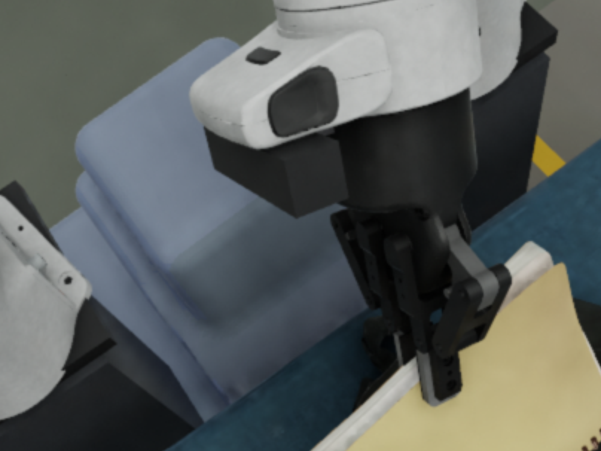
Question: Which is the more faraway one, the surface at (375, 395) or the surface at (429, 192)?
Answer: The surface at (375, 395).

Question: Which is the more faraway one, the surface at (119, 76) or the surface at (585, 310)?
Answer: The surface at (119, 76).

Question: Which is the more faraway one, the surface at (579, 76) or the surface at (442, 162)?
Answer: The surface at (579, 76).

